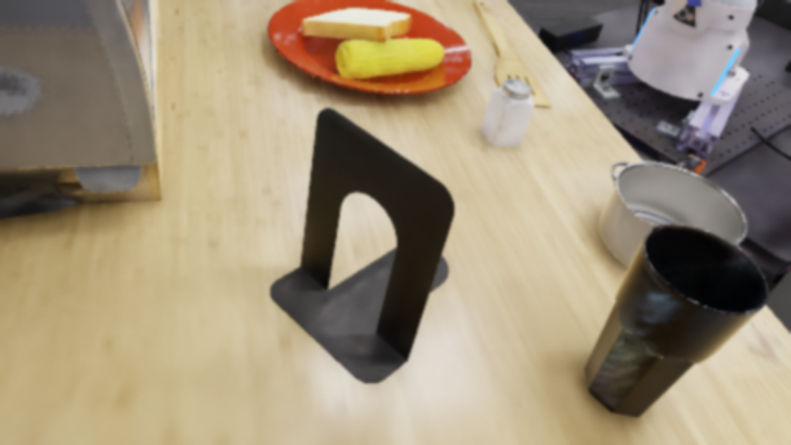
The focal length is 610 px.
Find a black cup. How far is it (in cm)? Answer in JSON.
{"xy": [700, 311], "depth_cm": 35.0}
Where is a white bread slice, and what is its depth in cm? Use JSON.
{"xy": [370, 30], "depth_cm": 70.9}
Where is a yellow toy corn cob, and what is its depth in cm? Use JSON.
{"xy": [356, 51], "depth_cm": 69.6}
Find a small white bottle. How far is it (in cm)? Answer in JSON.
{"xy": [515, 99], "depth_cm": 64.4}
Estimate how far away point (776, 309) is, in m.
1.465
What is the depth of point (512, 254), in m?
0.552
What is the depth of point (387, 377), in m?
0.432
